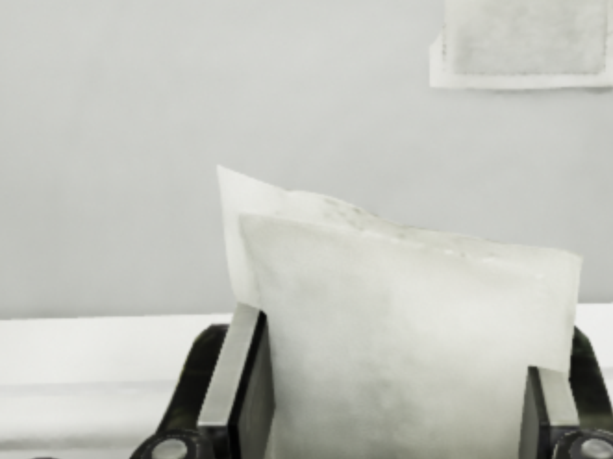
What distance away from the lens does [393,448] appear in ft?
0.52

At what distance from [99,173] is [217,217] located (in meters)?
0.06

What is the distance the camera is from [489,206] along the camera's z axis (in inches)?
14.66

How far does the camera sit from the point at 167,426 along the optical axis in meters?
0.14

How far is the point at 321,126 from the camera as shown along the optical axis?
13.92 inches

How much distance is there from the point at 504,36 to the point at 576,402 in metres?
0.21

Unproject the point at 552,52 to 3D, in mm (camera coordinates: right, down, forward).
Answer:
(98, -70, 314)

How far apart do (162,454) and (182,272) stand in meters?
0.29

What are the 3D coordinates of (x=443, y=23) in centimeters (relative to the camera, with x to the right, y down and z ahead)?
(5.4, -8.3, 31.9)

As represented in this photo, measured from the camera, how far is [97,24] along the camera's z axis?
33.3cm

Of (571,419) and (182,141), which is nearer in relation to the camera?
(571,419)

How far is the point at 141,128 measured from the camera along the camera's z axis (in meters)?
0.36

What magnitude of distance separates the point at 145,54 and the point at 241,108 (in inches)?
1.75

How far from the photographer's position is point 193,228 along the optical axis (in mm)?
393

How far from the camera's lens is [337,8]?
0.32 m

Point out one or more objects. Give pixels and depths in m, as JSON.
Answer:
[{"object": "single tea bag", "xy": [389, 306], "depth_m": 0.138}]

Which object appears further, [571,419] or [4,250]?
[4,250]
